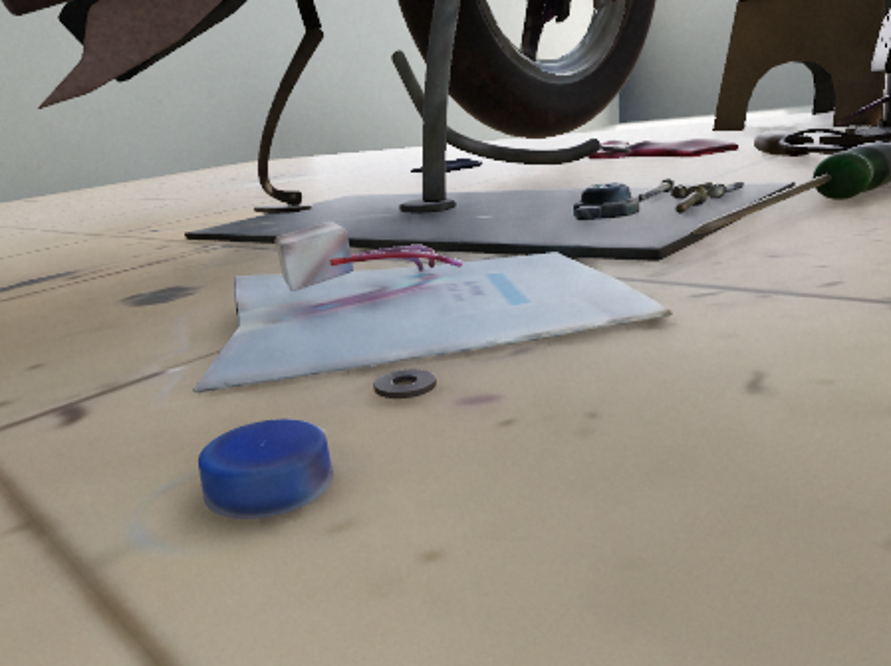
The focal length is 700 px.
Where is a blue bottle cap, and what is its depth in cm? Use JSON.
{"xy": [243, 476], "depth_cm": 18.3}
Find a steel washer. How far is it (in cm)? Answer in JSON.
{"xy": [403, 391], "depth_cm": 25.0}
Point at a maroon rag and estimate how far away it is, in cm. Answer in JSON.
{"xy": [719, 145], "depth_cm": 86.3}
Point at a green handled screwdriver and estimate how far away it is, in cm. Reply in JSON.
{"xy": [846, 177], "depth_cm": 47.1}
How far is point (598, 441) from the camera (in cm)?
20.2
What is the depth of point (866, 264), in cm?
33.3
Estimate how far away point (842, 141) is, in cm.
77.1
